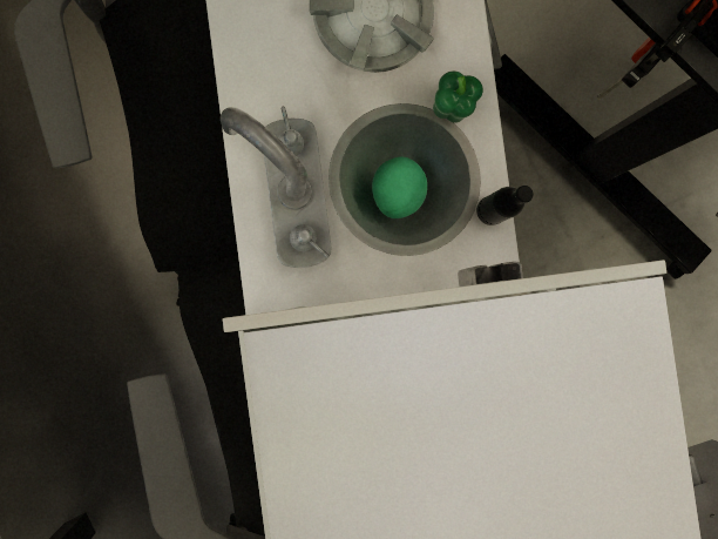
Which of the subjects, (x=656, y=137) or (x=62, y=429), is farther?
(x=62, y=429)

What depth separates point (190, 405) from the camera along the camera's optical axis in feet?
5.791

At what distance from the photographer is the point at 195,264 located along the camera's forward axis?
54.46 inches

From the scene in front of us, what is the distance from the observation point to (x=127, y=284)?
1.768 meters

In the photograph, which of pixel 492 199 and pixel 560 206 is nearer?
pixel 492 199

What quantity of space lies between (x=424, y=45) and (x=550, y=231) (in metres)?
1.017

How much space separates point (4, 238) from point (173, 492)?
2.802 ft

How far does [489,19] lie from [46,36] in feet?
1.948

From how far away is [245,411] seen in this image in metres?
1.336

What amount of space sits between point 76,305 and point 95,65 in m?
0.491

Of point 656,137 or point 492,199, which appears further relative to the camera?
point 656,137

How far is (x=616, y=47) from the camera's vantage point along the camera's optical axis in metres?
1.919

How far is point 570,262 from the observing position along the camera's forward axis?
6.147 feet

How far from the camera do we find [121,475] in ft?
5.713

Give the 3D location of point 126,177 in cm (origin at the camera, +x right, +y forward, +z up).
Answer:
(-47.2, 178.2, 18.6)

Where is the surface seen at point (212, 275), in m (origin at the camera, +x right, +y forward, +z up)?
(-0.226, 1.359, -0.009)

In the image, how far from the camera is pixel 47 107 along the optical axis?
44.80 inches
